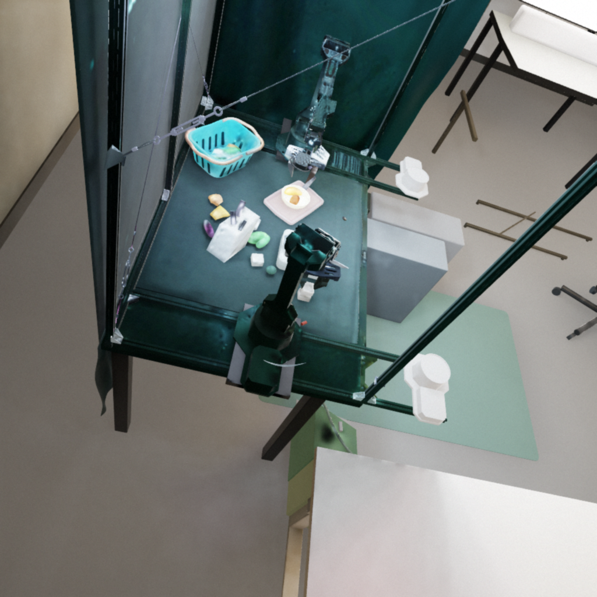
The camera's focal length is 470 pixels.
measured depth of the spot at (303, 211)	178 centimeters
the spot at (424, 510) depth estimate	131 centimeters
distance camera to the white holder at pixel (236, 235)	153 centimeters
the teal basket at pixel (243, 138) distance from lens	182 centimeters
